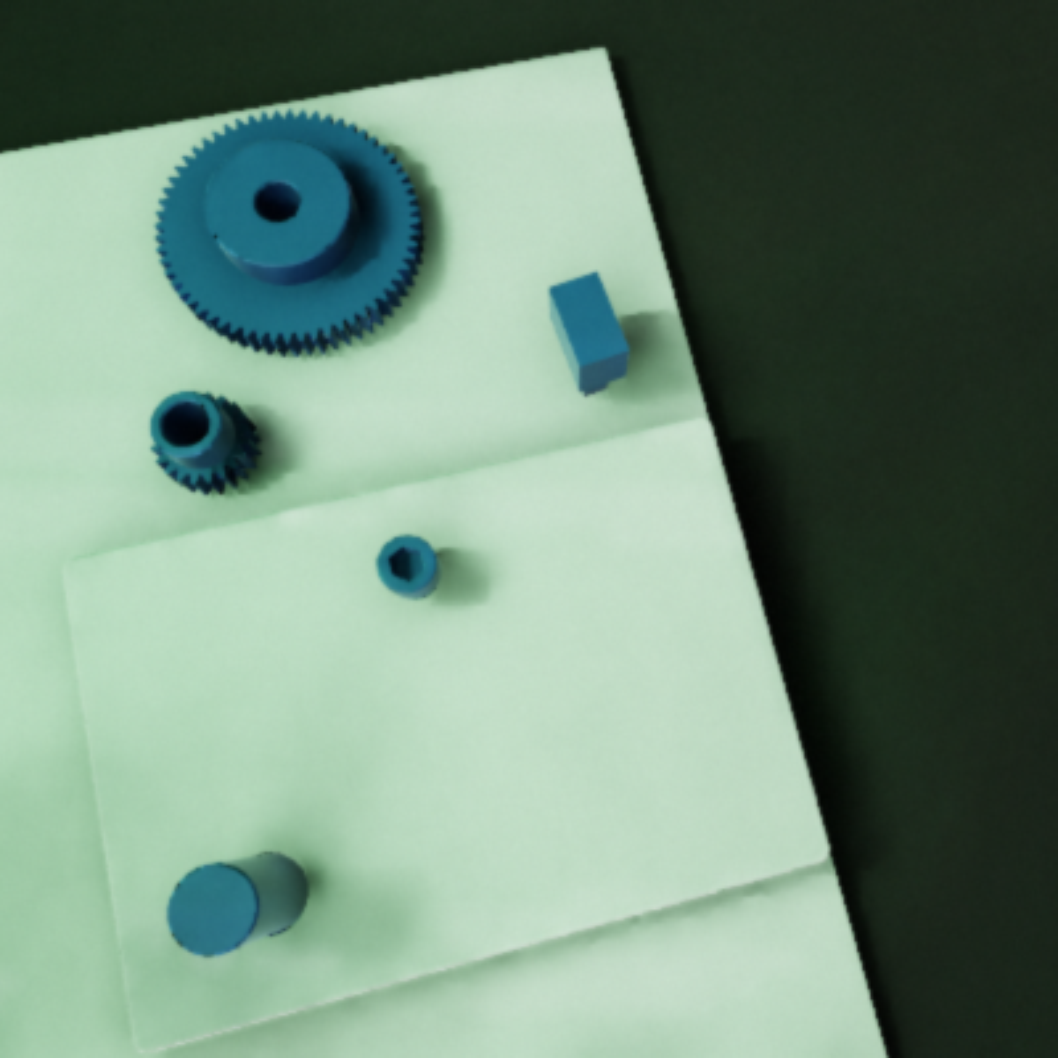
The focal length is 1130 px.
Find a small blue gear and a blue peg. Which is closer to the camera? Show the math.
Small blue gear: at (223, 427), depth ≈ 25.3 cm
Blue peg: at (249, 897), depth ≈ 20.3 cm
Compare the depths: 20.3 < 25.3
Answer: blue peg
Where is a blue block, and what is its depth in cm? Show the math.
Location: (585, 347)
Edge pixels: (567, 280), (608, 382)
Size in the image = √((608 − 567)² + (382 − 280)²) = 110 px
Actual size ≈ 2.6 cm
Distance = focal length × actual size / size in the image = 1130 × 2.6 / 110 = 26.7 cm
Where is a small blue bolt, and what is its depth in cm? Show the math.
Location: (406, 559)
Edge pixels: (386, 543), (433, 590)
Size in the image = √((433 − 386)² + (590 − 543)²) = 66 px
Actual size ≈ 1.4 cm
Distance = focal length × actual size / size in the image = 1130 × 1.4 / 66 = 24.0 cm
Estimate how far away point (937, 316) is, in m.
0.302
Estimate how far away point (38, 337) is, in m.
0.274
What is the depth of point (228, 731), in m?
0.244
